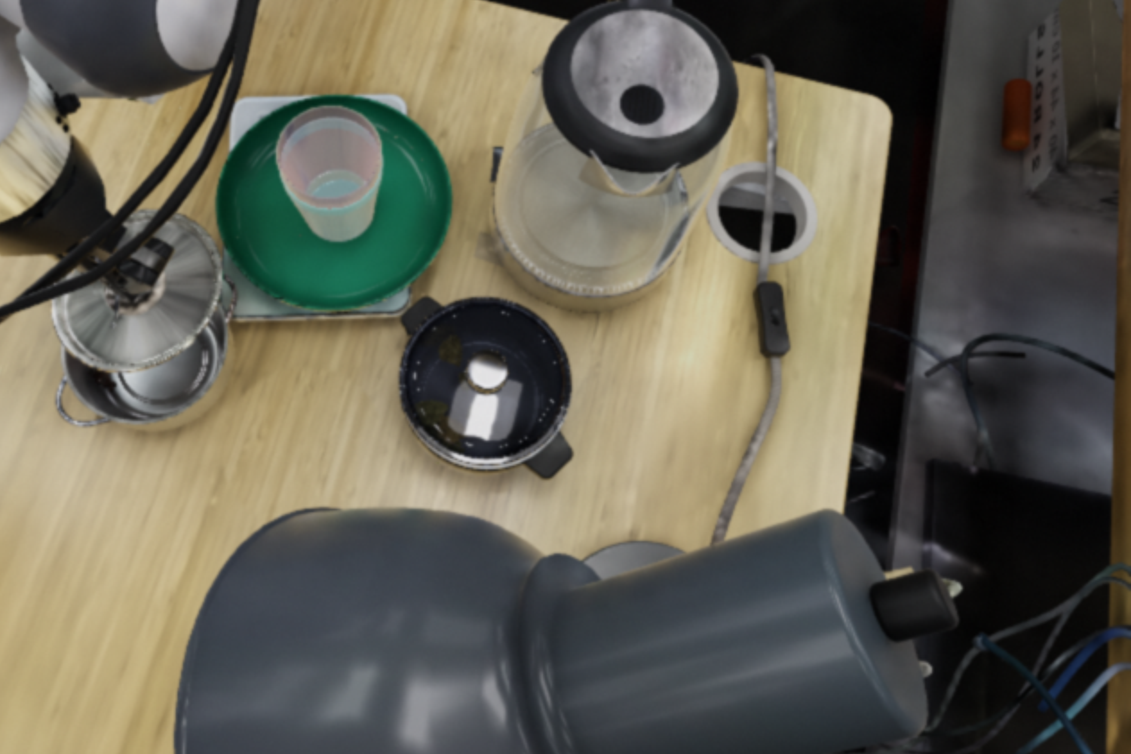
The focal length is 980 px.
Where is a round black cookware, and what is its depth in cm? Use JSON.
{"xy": [509, 368], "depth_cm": 69.5}
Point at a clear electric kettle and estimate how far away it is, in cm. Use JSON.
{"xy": [594, 181], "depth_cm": 60.8}
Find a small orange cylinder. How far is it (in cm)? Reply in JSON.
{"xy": [1017, 92], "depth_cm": 167.9}
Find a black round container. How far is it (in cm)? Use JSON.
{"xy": [551, 450], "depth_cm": 69.6}
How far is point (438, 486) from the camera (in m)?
0.737
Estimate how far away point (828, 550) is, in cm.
22.8
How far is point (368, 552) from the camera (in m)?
0.281
